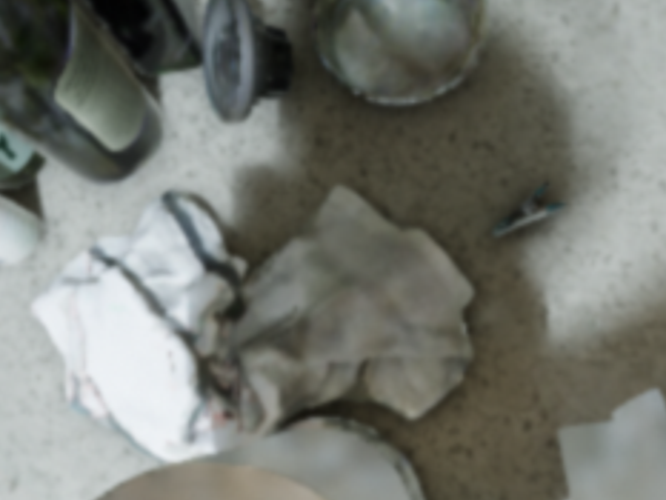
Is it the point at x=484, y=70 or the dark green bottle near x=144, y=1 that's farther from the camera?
The point at x=484, y=70

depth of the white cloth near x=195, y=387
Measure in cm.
Around 43.3 centimetres

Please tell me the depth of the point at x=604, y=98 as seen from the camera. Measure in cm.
Around 49.6 centimetres

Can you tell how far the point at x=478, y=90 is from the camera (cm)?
Around 50.7 centimetres

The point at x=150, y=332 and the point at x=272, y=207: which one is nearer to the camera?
The point at x=150, y=332

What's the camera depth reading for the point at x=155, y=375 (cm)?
Around 44.5 centimetres

